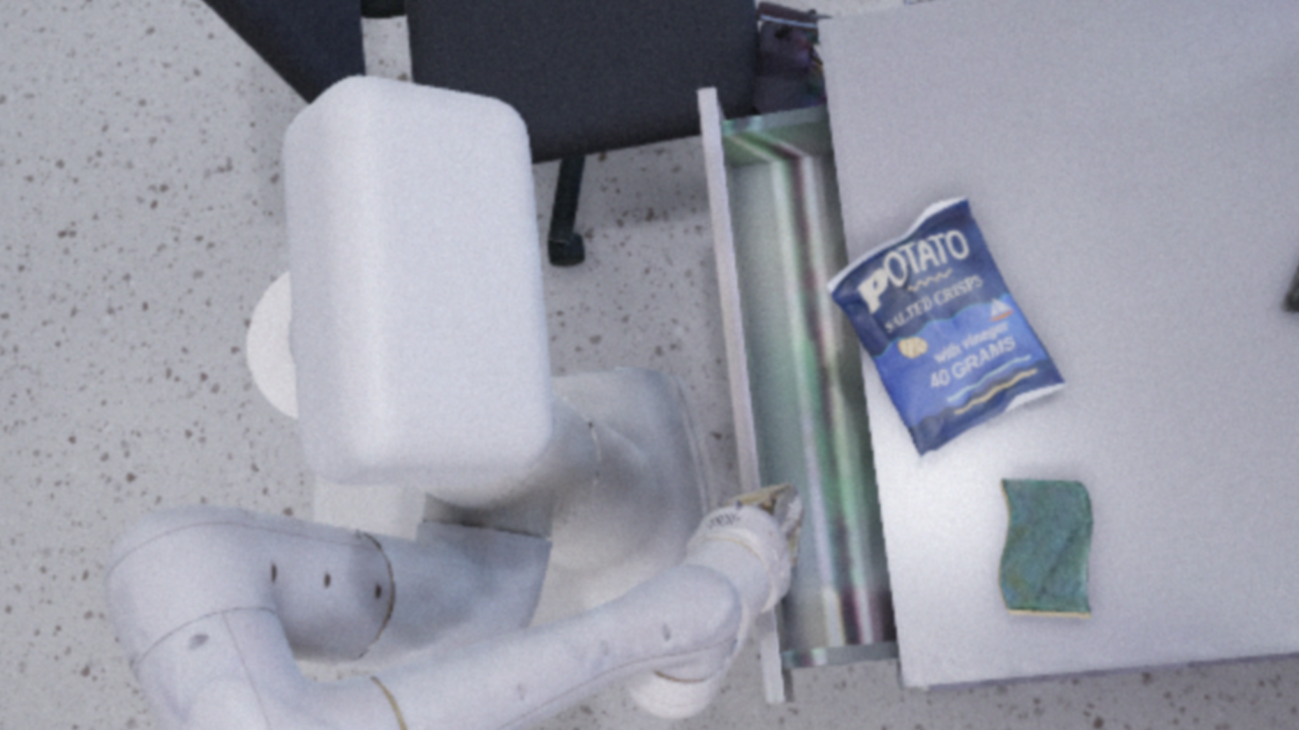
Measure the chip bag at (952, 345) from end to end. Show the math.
Real span ≈ 17.4 cm
Edges: (894, 238), (991, 417)
Apparent span = sqrt((991 - 894)^2 + (417 - 238)^2) = 204 px
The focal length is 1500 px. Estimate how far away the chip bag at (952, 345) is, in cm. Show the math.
Distance from the camera = focal length * real span / apparent span = 1500 * 17.4 / 204 = 127.9 cm
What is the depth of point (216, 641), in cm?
99.2
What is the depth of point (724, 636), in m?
1.169
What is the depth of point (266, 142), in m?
2.428
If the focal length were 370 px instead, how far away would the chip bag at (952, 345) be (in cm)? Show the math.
Distance from the camera = focal length * real span / apparent span = 370 * 17.4 / 204 = 31.6 cm
